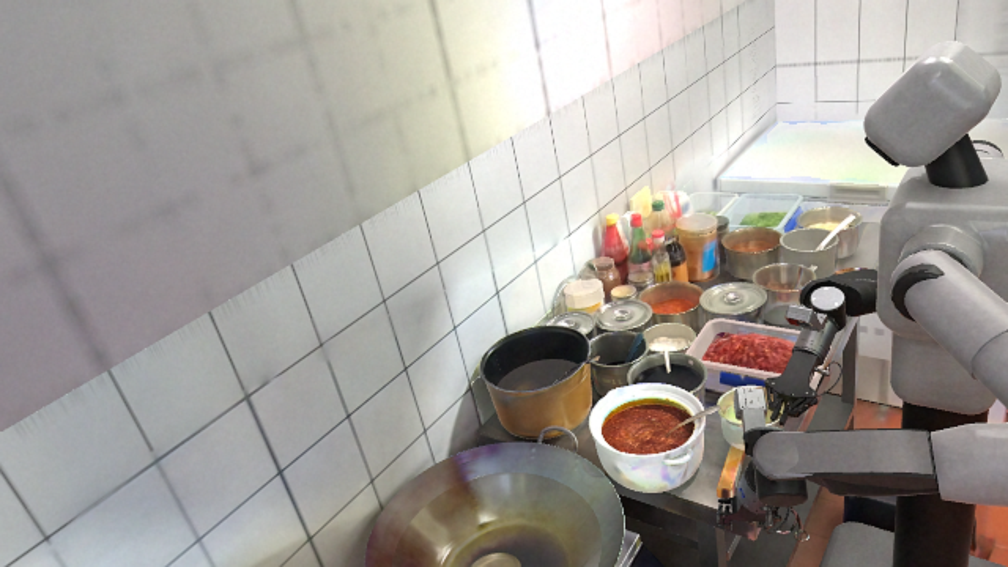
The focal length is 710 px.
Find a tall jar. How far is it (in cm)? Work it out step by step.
Pixel: (700, 237)
Edge pixels: (696, 214), (699, 281)
Apparent size = √((699 − 696)² + (281 − 214)²) = 67 px
True size ≈ 17.9 cm
Depth = focal length × true size / apparent size = 710 × 17.9 / 67 = 189.7 cm
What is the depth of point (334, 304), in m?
1.178
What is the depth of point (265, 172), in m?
1.043
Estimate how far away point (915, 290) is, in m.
0.931
